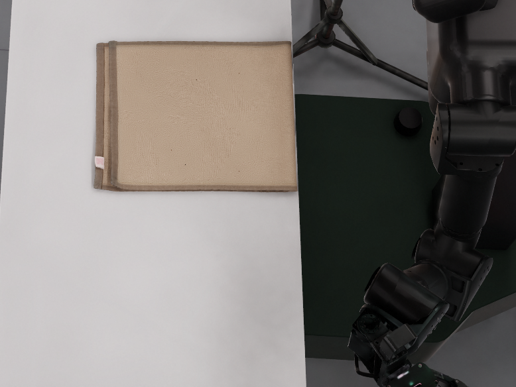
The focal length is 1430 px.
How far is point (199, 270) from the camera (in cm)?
280.2
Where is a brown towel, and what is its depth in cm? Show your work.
Pixel: (246, 144)
Opposite edges: (95, 115), (294, 116)
Size in the image = sqrt((294 - 95)^2 + (116 - 115)^2) = 199 px
Physical size: about 40.7 cm
Depth = focal length * physical size / size in the image = 1430 * 40.7 / 199 = 292.5 cm
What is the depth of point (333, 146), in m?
3.459
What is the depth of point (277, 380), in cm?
271.4
